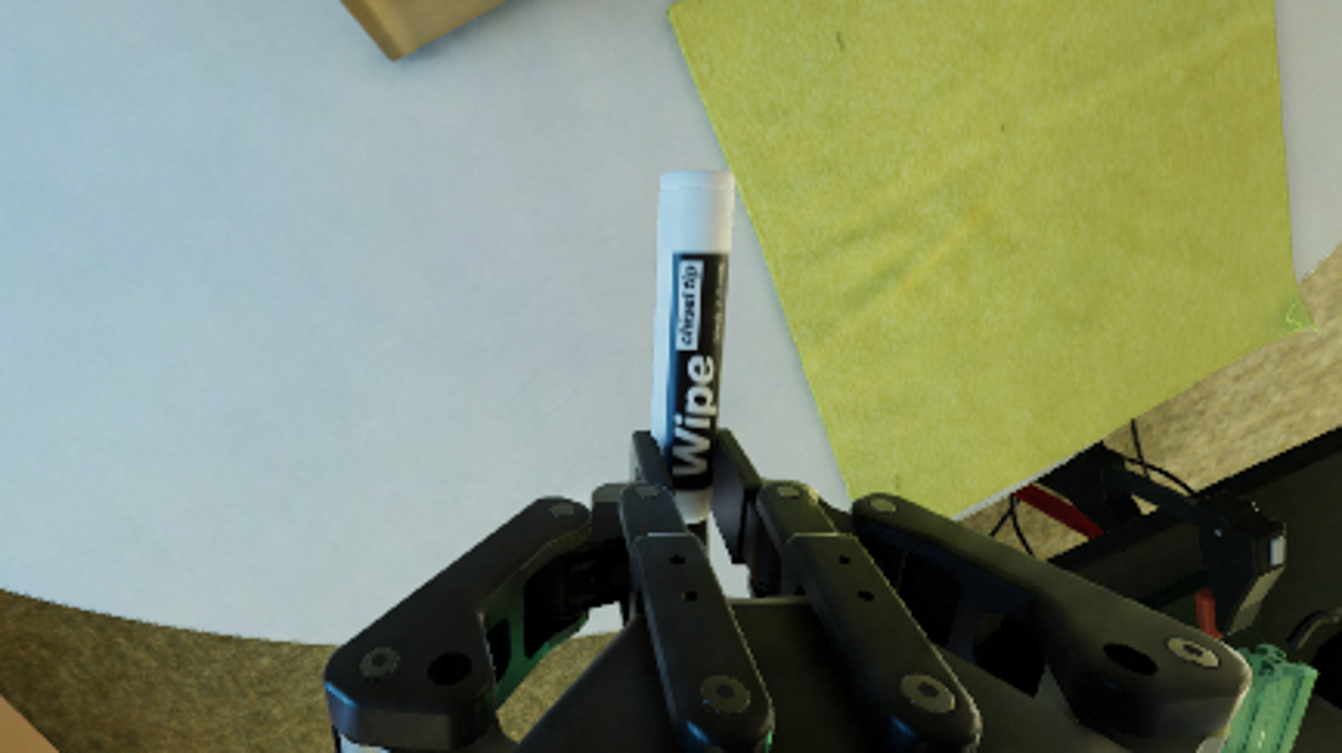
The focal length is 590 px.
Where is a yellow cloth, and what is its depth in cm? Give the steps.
Location: (956, 224)
Edges: (759, 244), (1276, 48)
Apparent size = sqrt((1276 - 759)^2 + (244 - 48)^2) = 553 px
Real size: about 31.5 cm
Distance from the camera = focal length * real size / apparent size = 590 * 31.5 / 553 = 33.6 cm
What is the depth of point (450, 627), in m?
0.089
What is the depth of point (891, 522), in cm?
11.7
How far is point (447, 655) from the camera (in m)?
0.084
